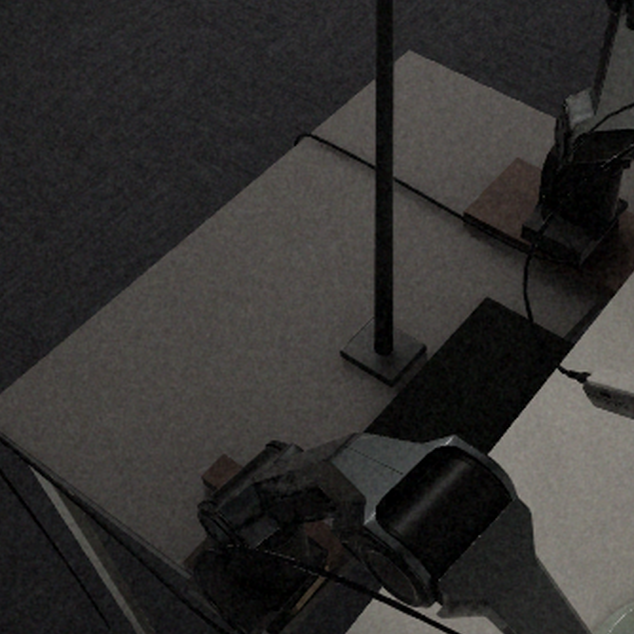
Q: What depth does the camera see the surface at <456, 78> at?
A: 1.50 m.
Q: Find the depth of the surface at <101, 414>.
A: 1.17 m.
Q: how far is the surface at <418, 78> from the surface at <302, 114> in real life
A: 1.07 m.
